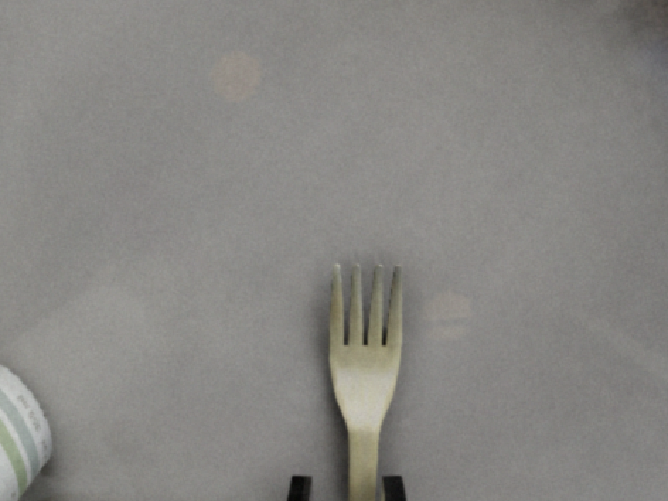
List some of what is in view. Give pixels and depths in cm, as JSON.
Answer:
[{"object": "pale yellow fork", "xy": [370, 381], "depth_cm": 13.8}]

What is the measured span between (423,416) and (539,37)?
14.5 cm

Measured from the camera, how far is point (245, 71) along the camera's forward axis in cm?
13.0

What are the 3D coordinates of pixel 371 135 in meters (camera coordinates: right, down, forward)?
(0.012, -0.037, 0.131)

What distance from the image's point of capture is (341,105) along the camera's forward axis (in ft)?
0.426

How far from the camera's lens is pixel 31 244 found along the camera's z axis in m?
0.144

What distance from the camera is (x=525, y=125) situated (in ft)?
0.416

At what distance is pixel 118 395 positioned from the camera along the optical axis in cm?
15.1

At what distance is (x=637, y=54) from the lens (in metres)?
0.119

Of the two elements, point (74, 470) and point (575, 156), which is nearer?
point (575, 156)

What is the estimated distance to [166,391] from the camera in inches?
5.86

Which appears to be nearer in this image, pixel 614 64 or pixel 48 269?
pixel 614 64

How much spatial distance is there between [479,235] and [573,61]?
2.93 inches

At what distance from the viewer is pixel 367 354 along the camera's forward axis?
0.447 ft

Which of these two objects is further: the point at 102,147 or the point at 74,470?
the point at 74,470

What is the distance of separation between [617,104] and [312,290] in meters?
0.132

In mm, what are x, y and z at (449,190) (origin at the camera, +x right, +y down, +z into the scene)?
(37, -20, 132)

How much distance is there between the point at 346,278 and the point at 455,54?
8.4 centimetres
